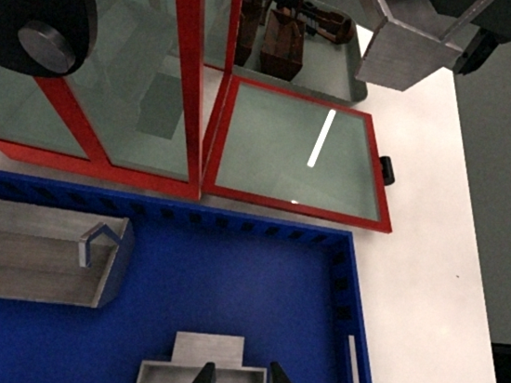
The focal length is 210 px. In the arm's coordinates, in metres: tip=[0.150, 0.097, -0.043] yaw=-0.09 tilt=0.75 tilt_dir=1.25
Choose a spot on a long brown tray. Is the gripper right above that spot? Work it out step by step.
Long brown tray: at (279, 42)
Spot straight below the gripper: (227, 358)
Error right in the image ~ 0.058 m
Error up in the image ~ 0.363 m
Image right, in the arm's axes = (cos(yaw), sin(yaw)) = (cos(-0.09), sin(-0.09)) = (0.996, -0.090)
Image up, in the arm's axes = (-sin(yaw), cos(yaw)) = (0.090, 0.996)
Move = error right * image right + error up * image up = 0.058 * (0.996, -0.090) + 0.363 * (0.090, 0.996) = (0.090, 0.356) m
Target = tip + move = (0.150, 0.097) + (0.090, 0.356) = (0.240, 0.453) m
Length of the move = sqrt(0.090**2 + 0.356**2) = 0.367 m
Lined up (within 0.02 m)? 0.367 >= 0.02, so no
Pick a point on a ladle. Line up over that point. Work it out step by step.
Ladle: at (313, 26)
Spot straight below the gripper: (227, 358)
Error right in the image ~ 0.118 m
Error up in the image ~ 0.429 m
Image right, in the arm's axes = (cos(yaw), sin(yaw)) = (cos(-0.09), sin(-0.09)) = (0.996, -0.090)
Image up, in the arm's axes = (-sin(yaw), cos(yaw)) = (0.090, 0.996)
Move = error right * image right + error up * image up = 0.118 * (0.996, -0.090) + 0.429 * (0.090, 0.996) = (0.156, 0.417) m
Target = tip + move = (0.150, 0.097) + (0.156, 0.417) = (0.306, 0.514) m
Length of the move = sqrt(0.156**2 + 0.417**2) = 0.445 m
Already lined up (within 0.02 m)? 0.445 >= 0.02, so no
